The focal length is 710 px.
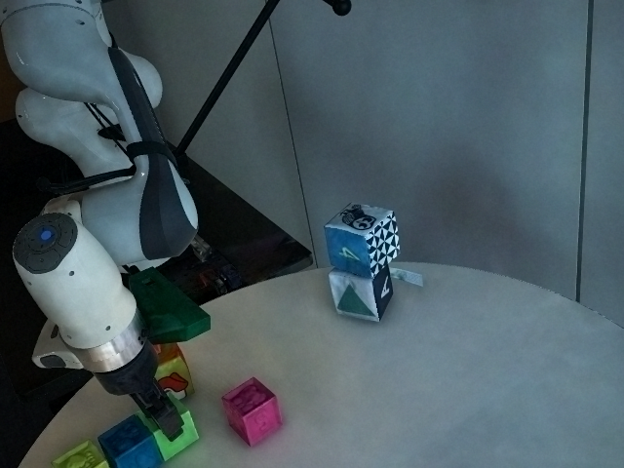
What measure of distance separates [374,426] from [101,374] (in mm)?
357

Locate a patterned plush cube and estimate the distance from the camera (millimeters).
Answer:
[355, 241], 1047 millimeters

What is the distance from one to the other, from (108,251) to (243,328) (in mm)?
401

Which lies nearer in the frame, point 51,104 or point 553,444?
point 553,444

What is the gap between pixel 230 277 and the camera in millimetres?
1321

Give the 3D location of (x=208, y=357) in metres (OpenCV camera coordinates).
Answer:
(-0.161, 0.191, 1.109)

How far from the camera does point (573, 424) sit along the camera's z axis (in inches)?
35.11

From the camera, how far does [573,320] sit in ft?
3.445

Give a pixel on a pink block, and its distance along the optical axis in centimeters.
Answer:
(261,407), 92.9 centimeters

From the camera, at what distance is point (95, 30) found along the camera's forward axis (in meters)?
0.857

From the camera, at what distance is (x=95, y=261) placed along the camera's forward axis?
28.75 inches

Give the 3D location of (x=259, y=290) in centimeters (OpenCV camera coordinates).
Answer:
(-9.0, 9.7, 123.7)

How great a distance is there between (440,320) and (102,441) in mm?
516

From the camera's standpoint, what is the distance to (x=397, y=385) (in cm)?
99.5

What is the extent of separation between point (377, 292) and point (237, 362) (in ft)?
0.782

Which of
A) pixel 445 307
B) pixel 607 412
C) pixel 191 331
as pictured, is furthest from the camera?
pixel 445 307

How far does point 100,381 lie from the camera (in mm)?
835

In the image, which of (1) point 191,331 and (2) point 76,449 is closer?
(1) point 191,331

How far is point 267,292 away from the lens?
122.9cm
